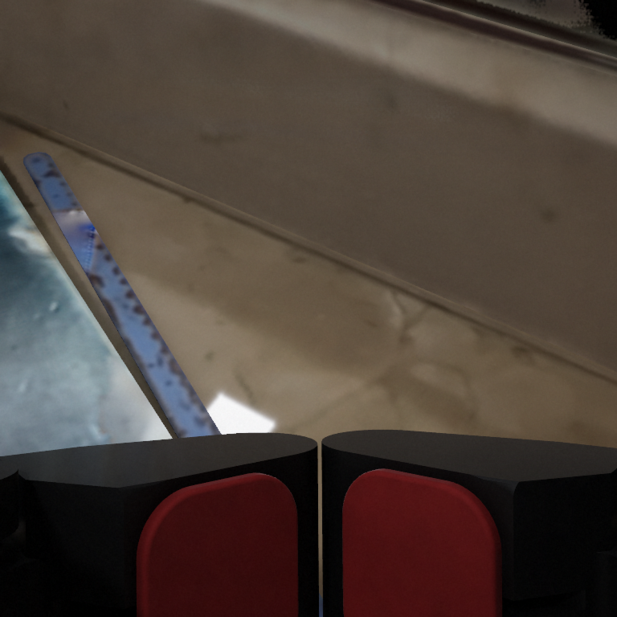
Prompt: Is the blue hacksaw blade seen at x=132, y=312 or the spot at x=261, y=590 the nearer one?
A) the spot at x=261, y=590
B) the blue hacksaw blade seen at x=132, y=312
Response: A)

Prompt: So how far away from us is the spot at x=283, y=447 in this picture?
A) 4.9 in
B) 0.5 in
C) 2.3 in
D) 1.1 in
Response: A)

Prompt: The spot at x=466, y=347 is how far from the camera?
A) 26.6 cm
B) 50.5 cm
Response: A)

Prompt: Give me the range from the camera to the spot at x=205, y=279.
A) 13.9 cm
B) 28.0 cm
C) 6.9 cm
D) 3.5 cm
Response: B)

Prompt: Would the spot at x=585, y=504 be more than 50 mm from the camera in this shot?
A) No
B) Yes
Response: B)

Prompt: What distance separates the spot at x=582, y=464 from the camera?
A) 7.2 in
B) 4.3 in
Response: B)

